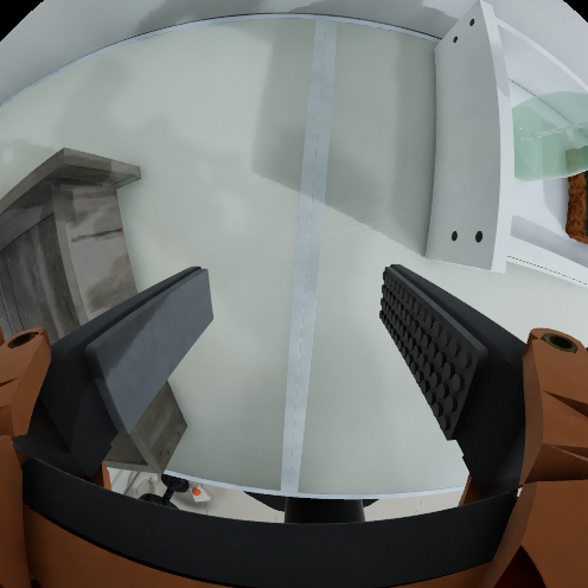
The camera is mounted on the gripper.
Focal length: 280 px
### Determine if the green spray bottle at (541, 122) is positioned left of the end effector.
no

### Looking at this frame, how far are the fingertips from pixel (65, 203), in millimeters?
205 millimeters

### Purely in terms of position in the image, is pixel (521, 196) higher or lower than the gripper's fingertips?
higher

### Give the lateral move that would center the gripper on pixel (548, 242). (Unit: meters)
0.267 meters to the right

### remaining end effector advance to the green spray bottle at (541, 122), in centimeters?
6.6 centimeters

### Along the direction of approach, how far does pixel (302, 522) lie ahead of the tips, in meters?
0.123 meters

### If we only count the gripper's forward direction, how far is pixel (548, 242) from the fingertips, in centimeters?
13.3 centimeters

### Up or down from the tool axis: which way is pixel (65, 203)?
up

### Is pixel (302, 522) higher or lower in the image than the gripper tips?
lower

